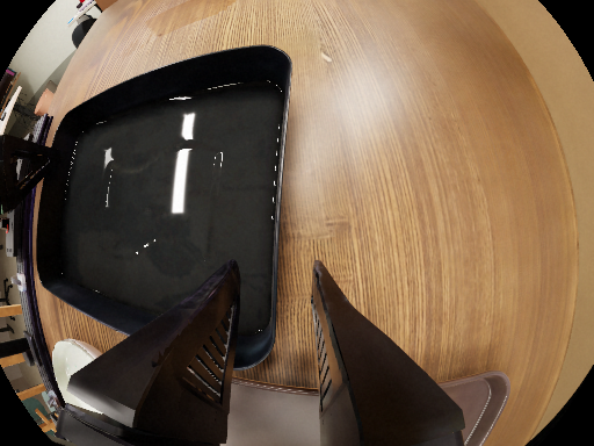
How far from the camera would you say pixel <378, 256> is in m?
0.134 m
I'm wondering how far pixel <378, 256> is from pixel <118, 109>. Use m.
0.256 m
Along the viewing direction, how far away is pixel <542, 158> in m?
0.123 m
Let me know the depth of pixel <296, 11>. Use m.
0.162 m
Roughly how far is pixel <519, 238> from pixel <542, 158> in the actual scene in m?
0.100 m
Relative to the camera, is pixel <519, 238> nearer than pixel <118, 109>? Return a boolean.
true
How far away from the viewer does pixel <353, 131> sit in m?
0.143 m
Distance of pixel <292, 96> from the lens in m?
0.150 m
